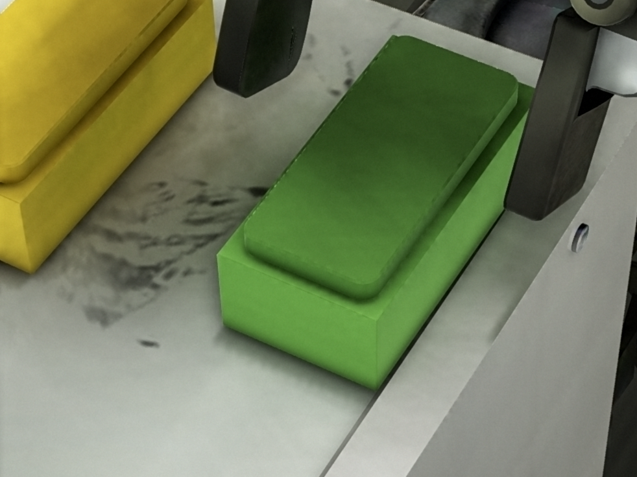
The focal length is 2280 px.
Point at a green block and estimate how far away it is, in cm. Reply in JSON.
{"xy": [323, 288], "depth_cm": 39.2}
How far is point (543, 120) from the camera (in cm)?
38.2
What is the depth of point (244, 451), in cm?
39.3
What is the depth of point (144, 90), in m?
0.432
